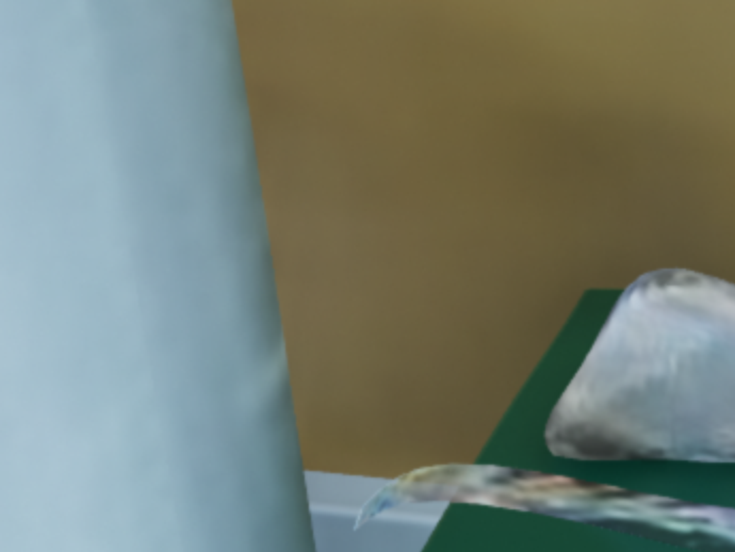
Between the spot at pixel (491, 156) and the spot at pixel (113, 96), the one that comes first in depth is the spot at pixel (113, 96).
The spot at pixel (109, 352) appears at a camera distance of 0.410 meters.
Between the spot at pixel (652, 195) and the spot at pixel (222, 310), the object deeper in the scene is the spot at pixel (652, 195).
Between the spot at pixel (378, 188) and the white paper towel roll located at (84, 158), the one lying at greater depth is the spot at pixel (378, 188).
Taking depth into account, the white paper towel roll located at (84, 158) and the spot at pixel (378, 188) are 0.136 meters apart.
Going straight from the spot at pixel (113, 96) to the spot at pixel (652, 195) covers 0.144 meters.
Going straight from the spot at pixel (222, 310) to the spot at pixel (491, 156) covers 0.110 meters.
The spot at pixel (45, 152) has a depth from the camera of 0.397 meters.
